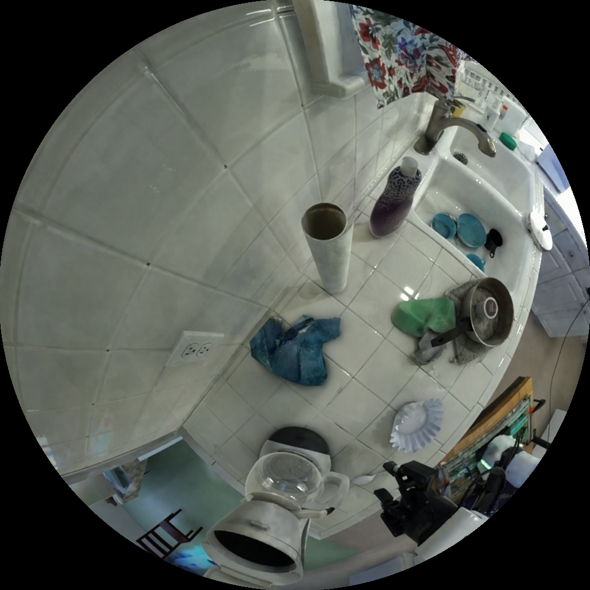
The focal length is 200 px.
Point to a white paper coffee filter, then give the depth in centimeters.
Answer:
(404, 427), 36.1 centimeters

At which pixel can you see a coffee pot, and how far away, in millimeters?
[290,484], 245 millimeters

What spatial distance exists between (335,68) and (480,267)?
74.9 cm

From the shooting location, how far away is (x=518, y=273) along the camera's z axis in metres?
0.35

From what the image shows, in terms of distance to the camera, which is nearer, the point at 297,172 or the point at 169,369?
the point at 297,172

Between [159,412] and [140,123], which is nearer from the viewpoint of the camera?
[140,123]

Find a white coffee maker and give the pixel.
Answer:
[264, 521]

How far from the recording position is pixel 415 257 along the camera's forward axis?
42.7cm

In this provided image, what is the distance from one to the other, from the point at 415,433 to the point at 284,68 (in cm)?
65.4

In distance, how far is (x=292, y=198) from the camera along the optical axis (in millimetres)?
265

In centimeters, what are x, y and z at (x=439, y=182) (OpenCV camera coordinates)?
(57.7, -44.8, 58.1)

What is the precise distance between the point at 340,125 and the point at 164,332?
0.37m

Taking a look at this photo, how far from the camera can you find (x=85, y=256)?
0.09 m

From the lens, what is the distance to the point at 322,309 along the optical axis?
45.5 centimetres

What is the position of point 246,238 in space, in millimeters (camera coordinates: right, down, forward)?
(-62, -72, 247)

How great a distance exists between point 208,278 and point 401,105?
0.55 metres

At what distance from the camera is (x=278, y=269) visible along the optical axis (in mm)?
380

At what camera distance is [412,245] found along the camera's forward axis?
43.4 centimetres

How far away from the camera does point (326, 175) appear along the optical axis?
288 millimetres

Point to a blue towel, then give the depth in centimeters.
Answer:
[309,360], 40.0 centimeters

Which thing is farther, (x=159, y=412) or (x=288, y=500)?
(x=159, y=412)

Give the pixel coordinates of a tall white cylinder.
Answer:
(329, 246)
